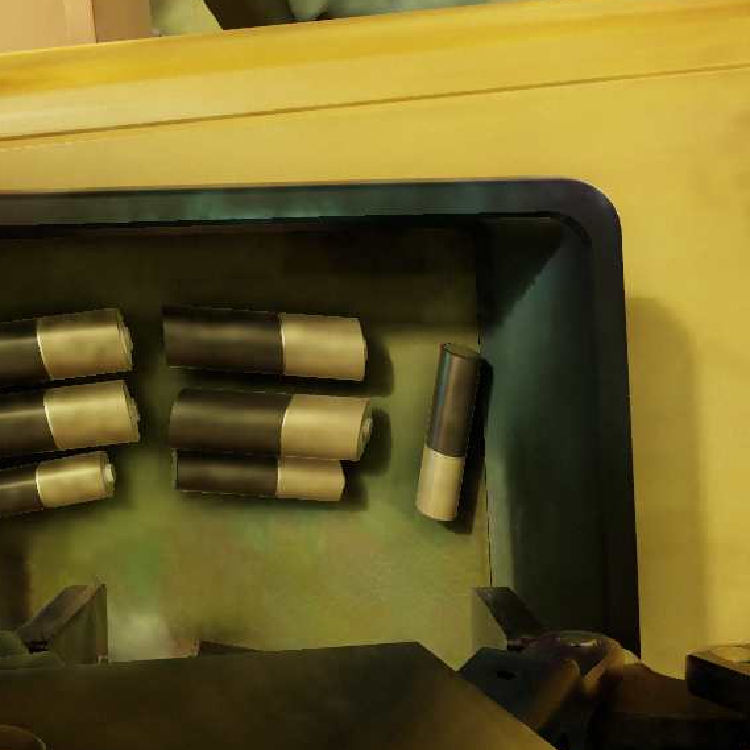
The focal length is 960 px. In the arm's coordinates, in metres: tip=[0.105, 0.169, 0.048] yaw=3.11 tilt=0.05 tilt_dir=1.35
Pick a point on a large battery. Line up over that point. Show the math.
Large battery: at (219, 421)
Going straight down, the gripper lands at: (305, 545)
Offset right in the image ~ -0.020 m
Offset up in the image ~ 0.033 m
Image right, in the arm's axes = (cos(yaw), sin(yaw)) = (cos(3.11), sin(3.11)) = (-1.000, 0.032)
Image up, in the arm's axes = (-sin(yaw), cos(yaw)) = (-0.032, -1.000)
Move = offset right * image right + offset up * image up = -0.020 * (-1.000, 0.032) + 0.033 * (-0.032, -1.000) = (0.019, -0.034) m
Target = tip + move = (0.105, 0.169) + (0.019, -0.034) = (0.124, 0.135) m
Distance to move = sqrt(0.019**2 + (-0.034)**2) = 0.039 m
Lined up before the move (within 0.02 m)? 0.039 >= 0.02, so no
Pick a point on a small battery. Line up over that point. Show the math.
Small battery: at (69, 481)
Going straight down, the gripper lands at: (305, 545)
Offset right in the image ~ -0.058 m
Offset up in the image ~ 0.017 m
Image right, in the arm's axes = (cos(yaw), sin(yaw)) = (cos(3.11), sin(3.11)) = (-1.000, 0.032)
Image up, in the arm's axes = (-sin(yaw), cos(yaw)) = (-0.032, -1.000)
Move = offset right * image right + offset up * image up = -0.058 * (-1.000, 0.032) + 0.017 * (-0.032, -1.000) = (0.057, -0.019) m
Target = tip + move = (0.105, 0.169) + (0.057, -0.019) = (0.162, 0.150) m
Distance to move = sqrt(0.057**2 + (-0.019)**2) = 0.060 m
Lined up before the move (within 0.02 m)? 0.060 >= 0.02, so no
